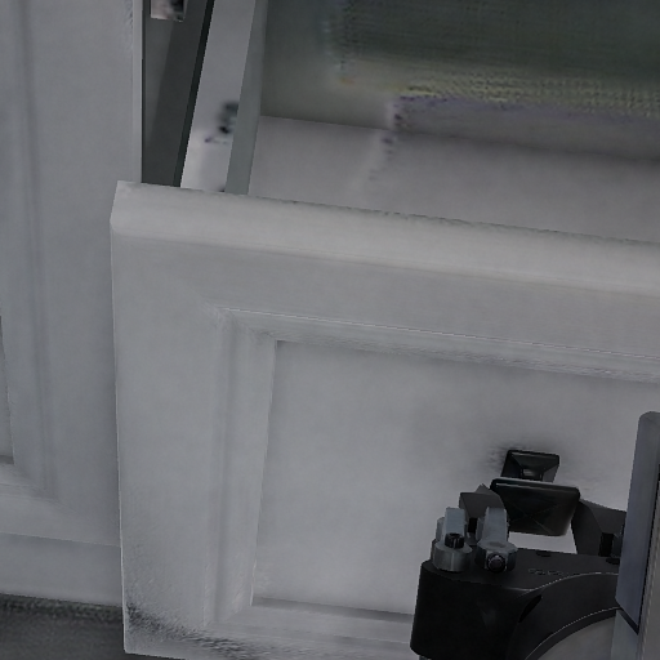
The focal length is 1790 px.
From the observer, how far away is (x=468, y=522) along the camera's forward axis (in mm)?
540

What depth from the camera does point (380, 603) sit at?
69.7 centimetres

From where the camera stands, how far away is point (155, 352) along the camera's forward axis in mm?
559

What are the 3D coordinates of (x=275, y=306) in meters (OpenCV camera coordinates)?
(-0.016, -0.007, 0.533)

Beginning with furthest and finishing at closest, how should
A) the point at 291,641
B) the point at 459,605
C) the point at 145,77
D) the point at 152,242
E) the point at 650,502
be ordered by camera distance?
the point at 291,641, the point at 145,77, the point at 152,242, the point at 459,605, the point at 650,502

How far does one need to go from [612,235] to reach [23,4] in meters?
0.339

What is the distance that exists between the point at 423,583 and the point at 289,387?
0.118m

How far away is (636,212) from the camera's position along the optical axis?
0.808 meters

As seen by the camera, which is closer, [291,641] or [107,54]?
[107,54]

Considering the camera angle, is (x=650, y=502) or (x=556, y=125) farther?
(x=556, y=125)

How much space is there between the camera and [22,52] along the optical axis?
56.3cm

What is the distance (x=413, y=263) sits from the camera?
512 mm

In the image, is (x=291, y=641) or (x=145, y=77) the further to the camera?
(x=291, y=641)

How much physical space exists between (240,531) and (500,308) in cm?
16.9

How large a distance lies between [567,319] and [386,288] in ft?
0.179

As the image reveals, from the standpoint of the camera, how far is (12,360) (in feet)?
2.269

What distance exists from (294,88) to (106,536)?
8.60 inches

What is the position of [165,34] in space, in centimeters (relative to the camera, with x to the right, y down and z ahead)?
(-5.9, -10.7, 64.6)

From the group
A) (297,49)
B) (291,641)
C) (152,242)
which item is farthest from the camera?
(297,49)

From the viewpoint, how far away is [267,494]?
63.7 centimetres

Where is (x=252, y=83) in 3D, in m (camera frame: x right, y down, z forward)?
(-0.031, -0.098, 0.712)

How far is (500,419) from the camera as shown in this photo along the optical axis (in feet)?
1.921

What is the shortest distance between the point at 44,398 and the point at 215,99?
0.152 meters
